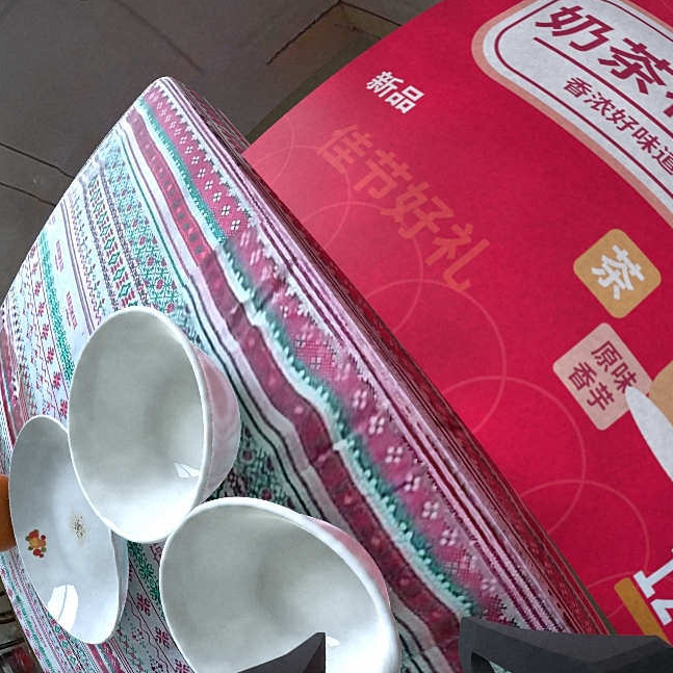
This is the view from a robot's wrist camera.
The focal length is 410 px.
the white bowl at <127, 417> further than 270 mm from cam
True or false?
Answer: False.
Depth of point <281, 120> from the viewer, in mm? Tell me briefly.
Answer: Point <281, 120> is at a depth of 234 mm.
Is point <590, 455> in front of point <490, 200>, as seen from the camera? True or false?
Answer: True.
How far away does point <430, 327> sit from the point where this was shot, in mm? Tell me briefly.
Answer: Relative to the camera, point <430, 327> sits at a depth of 183 mm.
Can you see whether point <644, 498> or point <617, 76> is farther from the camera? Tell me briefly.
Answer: When point <644, 498> and point <617, 76> are compared by camera distance, the farther is point <617, 76>.
